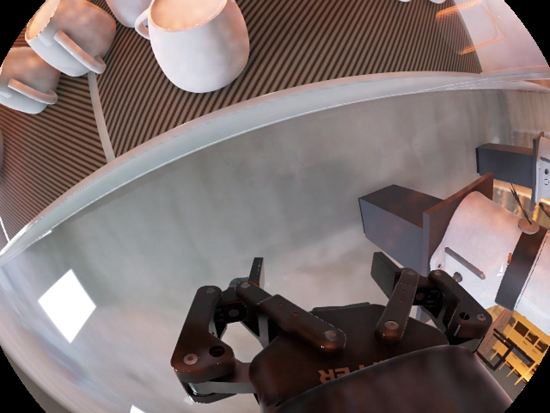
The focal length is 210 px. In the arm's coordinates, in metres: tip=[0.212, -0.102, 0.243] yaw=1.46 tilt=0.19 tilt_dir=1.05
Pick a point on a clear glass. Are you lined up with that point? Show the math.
Clear glass: pixel (457, 50)
Spot straight below the gripper: (269, 188)
Gap right in the picture ≈ 0.251 m
Gap up in the picture ≈ 0.259 m
Picture right, in the arm's axes = (cos(yaw), sin(yaw)) = (cos(1.46), sin(1.46)) = (0.111, 0.994)
Picture up, in the arm's axes = (-sin(yaw), cos(yaw)) = (-0.994, 0.111)
Move = gap right · picture right + gap up · picture up = 0.251 · (0.111, 0.994) + 0.259 · (-0.994, 0.111) = (-0.230, 0.278) m
New position = tip + move = (0.212, -0.102) + (-0.230, 0.278) = (-0.018, 0.176) m
Distance to move = √((-0.230)² + 0.278²) = 0.361 m
Lined up (within 0.02 m)? 0.361 ≥ 0.02, so no
